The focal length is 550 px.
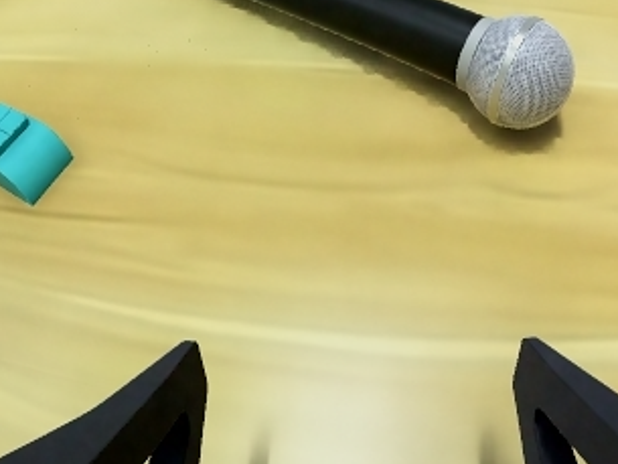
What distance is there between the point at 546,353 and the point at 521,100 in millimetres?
139

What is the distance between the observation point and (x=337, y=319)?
193 millimetres

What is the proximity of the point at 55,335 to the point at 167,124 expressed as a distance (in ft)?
0.36

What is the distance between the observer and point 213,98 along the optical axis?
259 mm

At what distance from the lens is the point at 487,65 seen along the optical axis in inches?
8.04

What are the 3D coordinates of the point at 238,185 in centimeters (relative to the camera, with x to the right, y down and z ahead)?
(-3.0, -1.9, 22.8)

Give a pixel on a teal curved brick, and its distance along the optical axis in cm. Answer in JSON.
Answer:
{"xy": [1, 148], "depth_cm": 22.0}

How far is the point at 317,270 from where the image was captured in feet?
0.67

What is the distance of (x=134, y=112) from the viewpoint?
0.26m

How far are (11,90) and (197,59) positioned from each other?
0.11 metres

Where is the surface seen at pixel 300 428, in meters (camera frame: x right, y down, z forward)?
(-0.004, 0.065, 0.173)

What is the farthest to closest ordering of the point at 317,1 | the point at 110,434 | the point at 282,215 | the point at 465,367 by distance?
the point at 317,1, the point at 282,215, the point at 465,367, the point at 110,434

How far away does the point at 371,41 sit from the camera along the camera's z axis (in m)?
0.24

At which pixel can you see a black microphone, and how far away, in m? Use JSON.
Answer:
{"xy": [505, 73], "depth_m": 0.199}

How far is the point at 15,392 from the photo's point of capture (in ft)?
0.60

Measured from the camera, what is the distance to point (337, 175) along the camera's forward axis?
22.8cm

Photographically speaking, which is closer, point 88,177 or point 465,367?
point 465,367

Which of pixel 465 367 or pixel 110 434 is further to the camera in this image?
pixel 465 367

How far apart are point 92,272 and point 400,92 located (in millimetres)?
162
